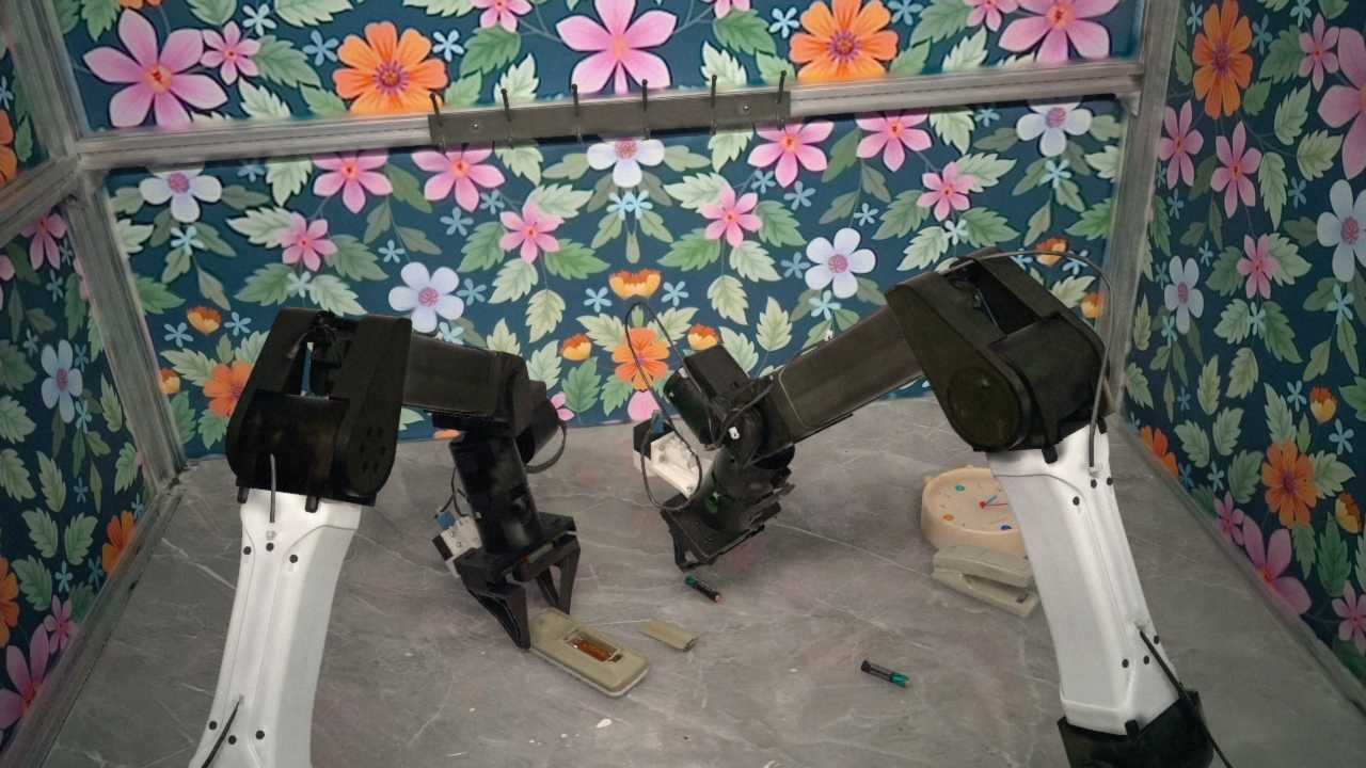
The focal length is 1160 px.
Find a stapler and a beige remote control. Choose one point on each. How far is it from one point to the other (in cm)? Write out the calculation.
Stapler: pixel (973, 572), depth ≈ 111.7 cm
Beige remote control: pixel (623, 661), depth ≈ 103.8 cm
Difference in the image plane ≈ 33.9 cm
Depth difference = 111.7 − 103.8 = 7.9 cm
Total distance = √(difference in the image plane² + depth difference²) = √(33.9² + 7.9²) = 34.8 cm
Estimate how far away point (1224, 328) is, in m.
1.248
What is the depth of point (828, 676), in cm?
104.1
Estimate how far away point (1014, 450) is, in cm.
72.6
